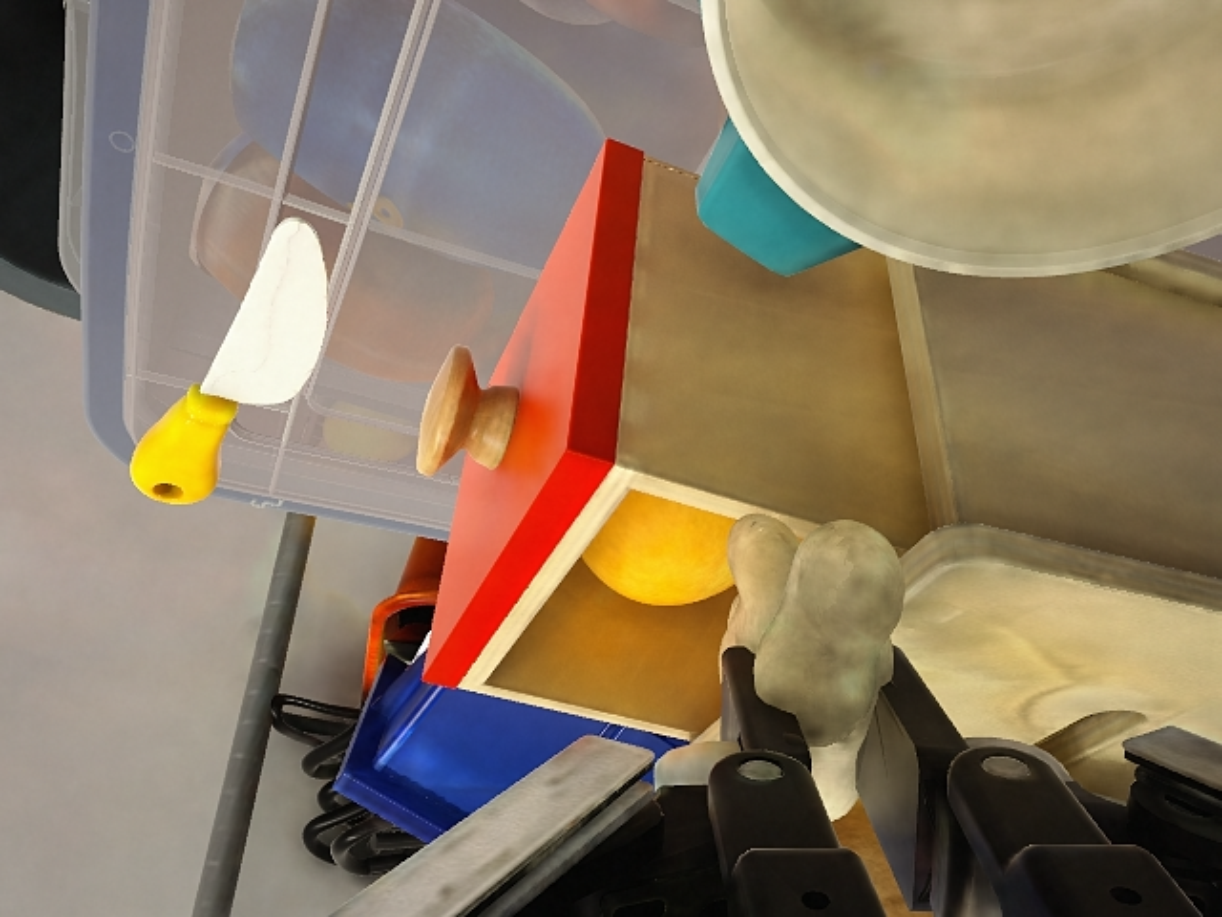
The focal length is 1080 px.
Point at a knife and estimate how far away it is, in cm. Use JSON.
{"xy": [281, 341], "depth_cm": 30.6}
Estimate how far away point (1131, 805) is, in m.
0.119
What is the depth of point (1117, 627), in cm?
20.9
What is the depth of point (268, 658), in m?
0.832
